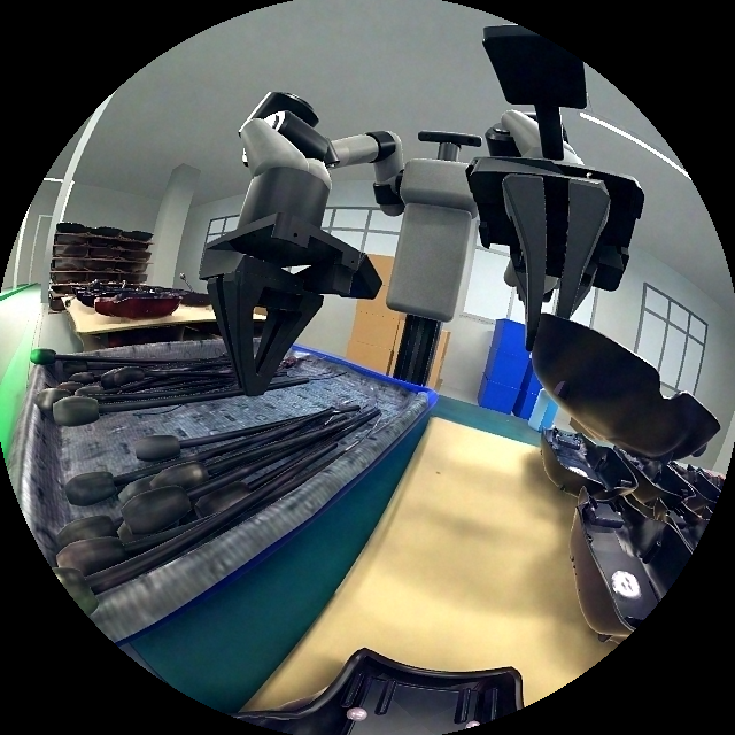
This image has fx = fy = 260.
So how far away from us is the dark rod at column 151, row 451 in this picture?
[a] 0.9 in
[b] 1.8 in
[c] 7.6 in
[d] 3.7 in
[d]

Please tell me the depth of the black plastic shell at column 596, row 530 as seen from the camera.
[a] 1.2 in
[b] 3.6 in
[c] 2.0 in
[b]

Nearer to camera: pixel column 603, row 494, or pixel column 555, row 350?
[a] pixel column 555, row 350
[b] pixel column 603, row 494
[a]

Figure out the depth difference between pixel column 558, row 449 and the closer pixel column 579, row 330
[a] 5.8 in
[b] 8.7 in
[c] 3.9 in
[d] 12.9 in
[a]

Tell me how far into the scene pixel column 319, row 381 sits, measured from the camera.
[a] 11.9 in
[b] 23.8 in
[a]

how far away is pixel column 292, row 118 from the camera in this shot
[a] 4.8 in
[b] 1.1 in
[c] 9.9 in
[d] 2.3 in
[a]

